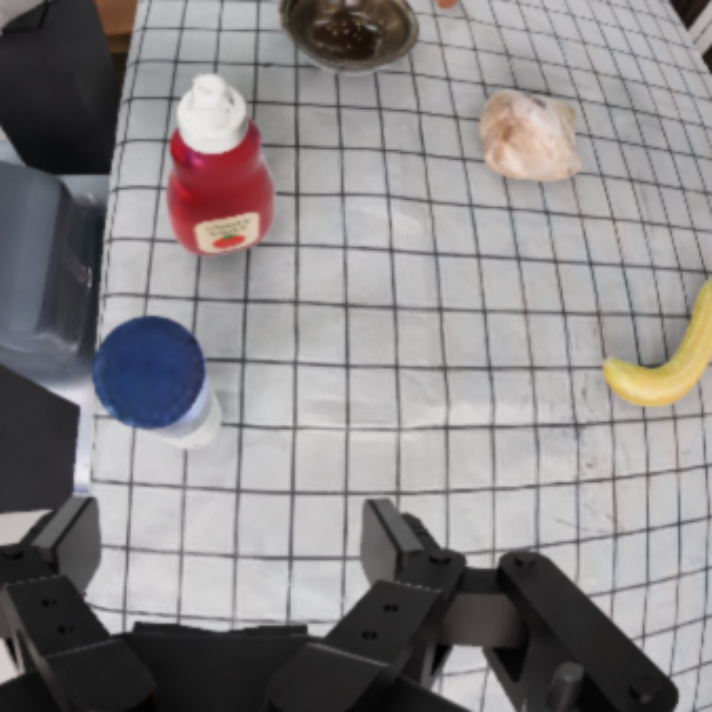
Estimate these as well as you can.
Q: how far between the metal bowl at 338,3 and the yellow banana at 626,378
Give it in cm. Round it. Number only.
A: 44
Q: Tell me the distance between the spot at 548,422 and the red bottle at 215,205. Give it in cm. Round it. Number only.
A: 30
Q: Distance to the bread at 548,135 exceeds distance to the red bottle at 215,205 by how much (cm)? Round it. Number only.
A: 13
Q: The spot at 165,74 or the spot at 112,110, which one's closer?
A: spot at 165,74
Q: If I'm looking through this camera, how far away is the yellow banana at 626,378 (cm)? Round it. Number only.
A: 43
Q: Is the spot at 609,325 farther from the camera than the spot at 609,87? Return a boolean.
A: False
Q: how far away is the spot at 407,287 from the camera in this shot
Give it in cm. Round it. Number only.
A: 44
